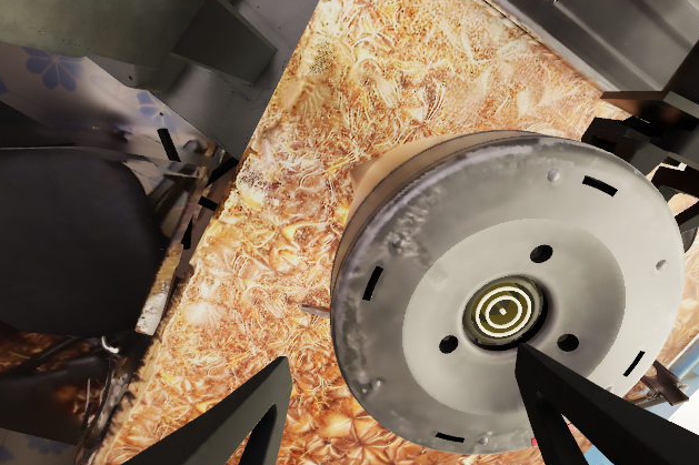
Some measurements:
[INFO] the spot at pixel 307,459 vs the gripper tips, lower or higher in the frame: lower
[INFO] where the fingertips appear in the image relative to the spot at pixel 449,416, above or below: above
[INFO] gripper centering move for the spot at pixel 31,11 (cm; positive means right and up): [-29.8, 16.2]
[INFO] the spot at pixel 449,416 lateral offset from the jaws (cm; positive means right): 2.3
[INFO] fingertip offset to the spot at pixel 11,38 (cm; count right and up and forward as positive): [-31.7, 14.1, 20.5]
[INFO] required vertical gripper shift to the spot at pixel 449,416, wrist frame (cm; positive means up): -4.4
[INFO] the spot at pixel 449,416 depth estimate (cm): 13.8
